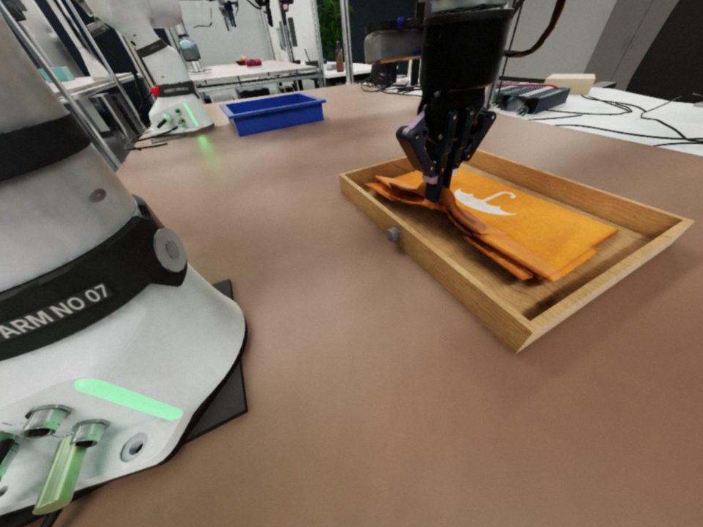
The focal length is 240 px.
less depth (the tub seen at x=306, y=108 vs the surface at x=657, y=381) - the surface at x=657, y=381
less depth (the surface at x=576, y=76 vs the surface at x=1, y=351) - the surface at x=1, y=351
less depth (the surface at x=419, y=108 vs the surface at x=643, y=176) - the surface at x=419, y=108
less depth (the surface at x=560, y=1 vs the surface at x=142, y=453) - the surface at x=560, y=1
Distance (the surface at x=576, y=76, the surface at x=643, y=176) - 35.5 in
